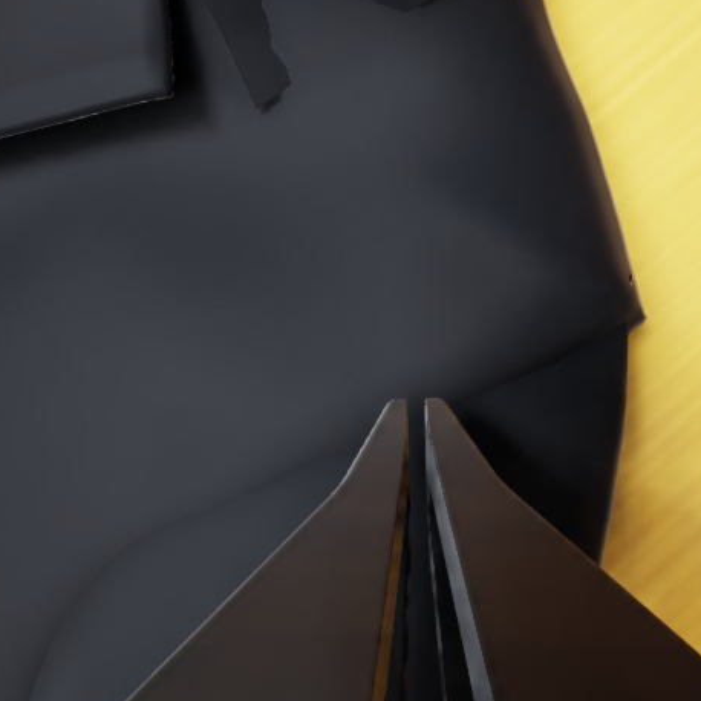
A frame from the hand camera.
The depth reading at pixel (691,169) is 15.3 centimetres.
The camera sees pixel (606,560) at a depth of 15.1 centimetres.
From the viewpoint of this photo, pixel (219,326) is 14.2 centimetres away.
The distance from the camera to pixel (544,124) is 13.7 centimetres.
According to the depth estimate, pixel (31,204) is 15.0 centimetres from the camera.
